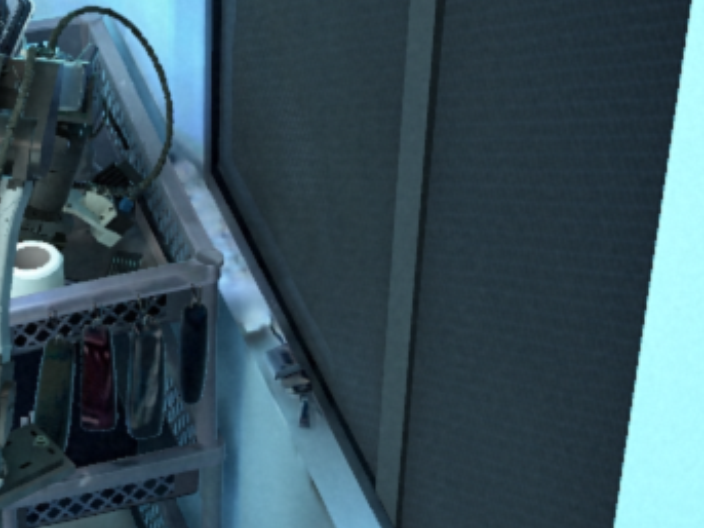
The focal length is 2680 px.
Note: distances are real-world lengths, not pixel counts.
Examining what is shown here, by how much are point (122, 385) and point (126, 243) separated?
294 mm

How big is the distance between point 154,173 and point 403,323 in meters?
0.569

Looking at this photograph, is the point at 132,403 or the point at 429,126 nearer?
the point at 429,126

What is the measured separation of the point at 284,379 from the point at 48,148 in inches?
17.12

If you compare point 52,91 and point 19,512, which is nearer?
point 52,91

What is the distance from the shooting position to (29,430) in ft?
9.635

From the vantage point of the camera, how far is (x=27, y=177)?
278.8 centimetres

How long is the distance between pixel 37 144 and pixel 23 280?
31.6 centimetres

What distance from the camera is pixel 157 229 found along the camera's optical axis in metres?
3.207

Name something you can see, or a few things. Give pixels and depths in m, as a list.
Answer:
- dark red hanging strip (103, 381): 3.042 m
- dark grey hanging strip (146, 368): 3.054 m

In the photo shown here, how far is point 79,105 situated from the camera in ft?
9.843

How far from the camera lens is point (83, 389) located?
3052 mm

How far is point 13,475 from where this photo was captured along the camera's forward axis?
2880 mm

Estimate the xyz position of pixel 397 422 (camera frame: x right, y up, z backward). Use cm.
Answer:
(4.7, -16.4, -278.6)

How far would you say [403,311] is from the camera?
269.8 centimetres

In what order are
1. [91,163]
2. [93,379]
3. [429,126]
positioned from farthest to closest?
1. [91,163]
2. [93,379]
3. [429,126]

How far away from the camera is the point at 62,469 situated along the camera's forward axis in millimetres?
2906

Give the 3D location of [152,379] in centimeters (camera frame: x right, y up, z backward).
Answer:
(-22.8, -13.2, -306.7)
